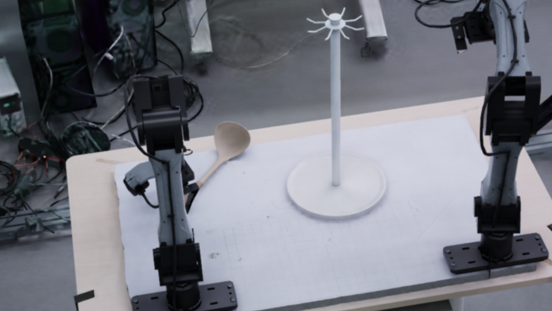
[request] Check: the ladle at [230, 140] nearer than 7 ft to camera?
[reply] No
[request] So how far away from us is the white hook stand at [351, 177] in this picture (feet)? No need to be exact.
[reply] About 9 ft
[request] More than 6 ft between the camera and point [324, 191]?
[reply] Yes
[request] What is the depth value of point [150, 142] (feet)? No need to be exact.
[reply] About 8 ft
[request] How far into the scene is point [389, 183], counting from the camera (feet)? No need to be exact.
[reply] About 9 ft
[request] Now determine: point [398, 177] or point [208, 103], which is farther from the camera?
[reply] Point [208, 103]
